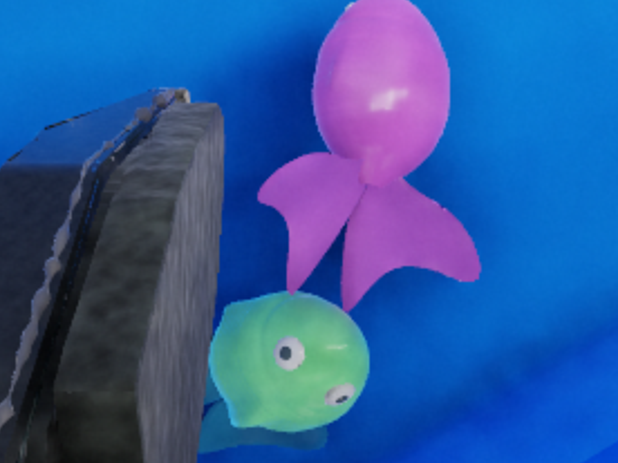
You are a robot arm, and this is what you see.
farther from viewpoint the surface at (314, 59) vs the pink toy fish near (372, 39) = the surface at (314, 59)
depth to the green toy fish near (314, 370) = 110 mm
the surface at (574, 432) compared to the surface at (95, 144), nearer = the surface at (95, 144)
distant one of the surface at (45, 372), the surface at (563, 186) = the surface at (563, 186)
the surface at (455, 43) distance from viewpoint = 148 mm
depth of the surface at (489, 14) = 147 mm
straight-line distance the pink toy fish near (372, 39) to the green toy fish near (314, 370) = 37 mm
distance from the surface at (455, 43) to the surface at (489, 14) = 6 mm
